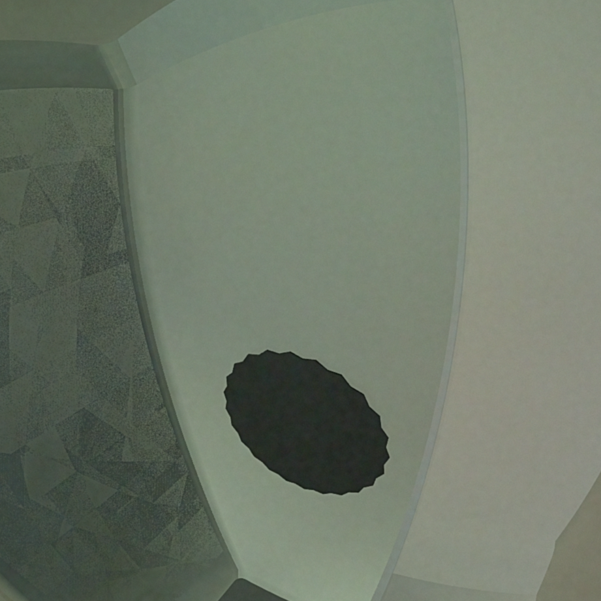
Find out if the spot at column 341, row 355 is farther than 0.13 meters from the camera no
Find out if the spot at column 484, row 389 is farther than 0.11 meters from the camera no
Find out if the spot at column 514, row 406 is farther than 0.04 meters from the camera yes
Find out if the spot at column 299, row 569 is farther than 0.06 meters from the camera yes
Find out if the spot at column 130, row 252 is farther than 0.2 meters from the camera no
